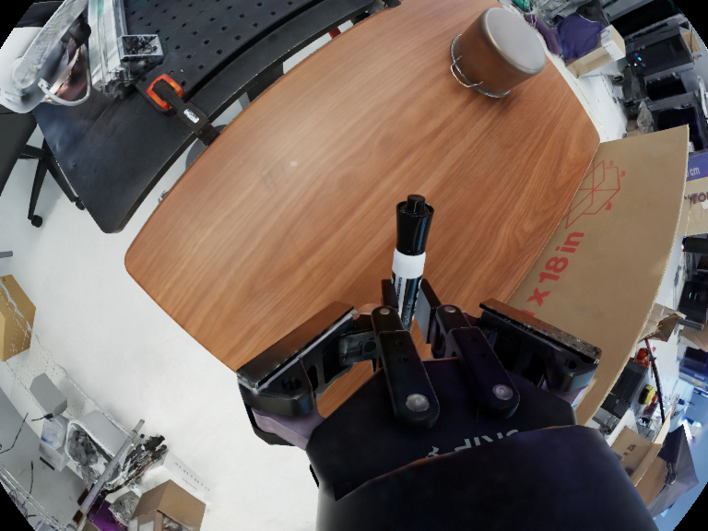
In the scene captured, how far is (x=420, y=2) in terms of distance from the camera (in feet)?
0.790

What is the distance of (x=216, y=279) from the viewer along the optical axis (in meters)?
0.242

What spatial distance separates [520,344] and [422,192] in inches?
7.51

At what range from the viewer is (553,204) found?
30.2cm

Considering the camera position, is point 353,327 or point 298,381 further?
point 353,327

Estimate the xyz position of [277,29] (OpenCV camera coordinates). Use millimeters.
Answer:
(-86, -265, 237)

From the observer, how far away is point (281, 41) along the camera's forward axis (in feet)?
0.789

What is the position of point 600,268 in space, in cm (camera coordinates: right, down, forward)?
(25.4, 0.3, 21.7)

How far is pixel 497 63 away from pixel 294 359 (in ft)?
1.013

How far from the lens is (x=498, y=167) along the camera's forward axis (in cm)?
28.1

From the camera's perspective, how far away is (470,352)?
87 millimetres

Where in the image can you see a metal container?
(492, 39)

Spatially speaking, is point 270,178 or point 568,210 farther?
point 568,210

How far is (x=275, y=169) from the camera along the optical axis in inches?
9.47

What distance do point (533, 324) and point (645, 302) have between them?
0.178 meters

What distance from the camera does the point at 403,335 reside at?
0.322 ft

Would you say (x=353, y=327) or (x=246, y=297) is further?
(x=246, y=297)

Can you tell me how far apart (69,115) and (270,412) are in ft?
1.409
